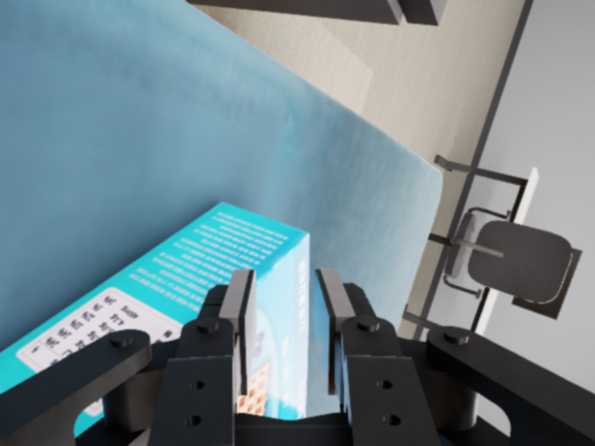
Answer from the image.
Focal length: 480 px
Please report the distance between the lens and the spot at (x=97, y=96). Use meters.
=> 0.169 meters
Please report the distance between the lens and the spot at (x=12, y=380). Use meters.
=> 0.155 meters
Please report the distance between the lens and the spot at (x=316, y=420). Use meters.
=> 0.082 meters
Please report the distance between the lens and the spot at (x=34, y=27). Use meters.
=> 0.143 meters
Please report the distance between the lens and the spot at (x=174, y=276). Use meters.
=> 0.201 meters
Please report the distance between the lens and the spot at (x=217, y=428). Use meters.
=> 0.069 meters
